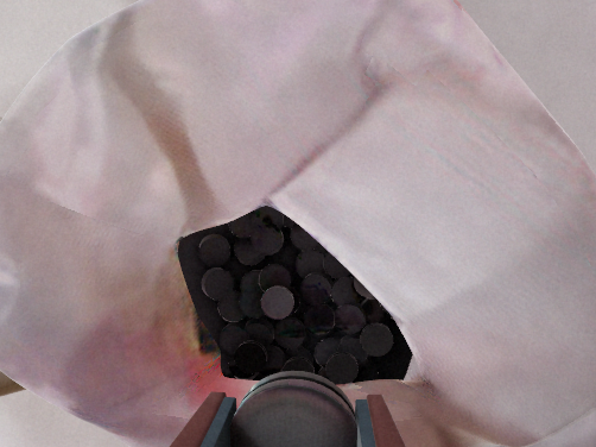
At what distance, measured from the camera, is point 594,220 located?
141mm

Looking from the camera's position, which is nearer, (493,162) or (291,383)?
(291,383)

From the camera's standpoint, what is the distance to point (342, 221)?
24.6cm

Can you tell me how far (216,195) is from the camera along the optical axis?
0.271 metres

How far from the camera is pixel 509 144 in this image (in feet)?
0.510

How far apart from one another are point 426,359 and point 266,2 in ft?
0.691

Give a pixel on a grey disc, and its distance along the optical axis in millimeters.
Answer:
(297, 435), 109 millimeters

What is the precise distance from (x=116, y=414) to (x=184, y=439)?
0.211m

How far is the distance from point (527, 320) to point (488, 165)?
0.223 ft

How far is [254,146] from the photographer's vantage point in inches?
9.06

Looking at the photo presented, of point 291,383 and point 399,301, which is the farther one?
point 399,301

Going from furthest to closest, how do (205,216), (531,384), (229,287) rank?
(229,287) → (205,216) → (531,384)

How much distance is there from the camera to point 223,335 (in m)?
0.488

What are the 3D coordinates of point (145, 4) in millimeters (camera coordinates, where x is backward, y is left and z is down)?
(-167, 62, -86)

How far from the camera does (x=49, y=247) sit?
22.1 cm

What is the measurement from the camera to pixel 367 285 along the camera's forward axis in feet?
0.881

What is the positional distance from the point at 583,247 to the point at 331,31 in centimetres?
12.5

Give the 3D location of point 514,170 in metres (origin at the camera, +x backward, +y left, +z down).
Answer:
(-0.157, -0.078, -0.019)
